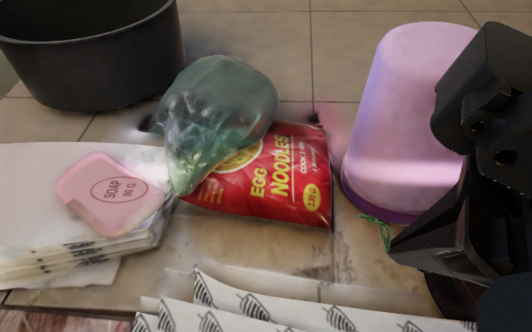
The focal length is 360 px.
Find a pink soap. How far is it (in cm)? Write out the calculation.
Position in the image: (102, 207)
Edges: (84, 221), (130, 169)
Size in the image = √((130 − 84)² + (221 − 169)²) = 69 px
Actual size ≈ 6.7 cm
Depth = focal length × actual size / size in the image = 360 × 6.7 / 69 = 35.0 cm
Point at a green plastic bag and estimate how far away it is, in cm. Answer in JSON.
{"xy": [216, 126], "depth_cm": 36.6}
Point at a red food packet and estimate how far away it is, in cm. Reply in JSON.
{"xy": [299, 157], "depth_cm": 36.8}
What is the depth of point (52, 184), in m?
0.37
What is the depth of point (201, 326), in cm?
27.0
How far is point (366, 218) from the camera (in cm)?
25.3
